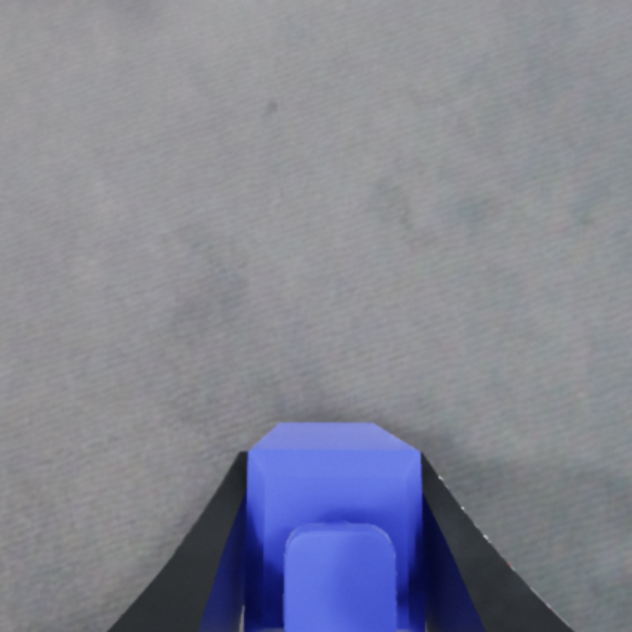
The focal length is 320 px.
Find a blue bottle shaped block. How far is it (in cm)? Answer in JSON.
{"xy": [332, 540], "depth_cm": 6.3}
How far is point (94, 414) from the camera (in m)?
0.171
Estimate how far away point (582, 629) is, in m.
0.152
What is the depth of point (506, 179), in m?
0.173
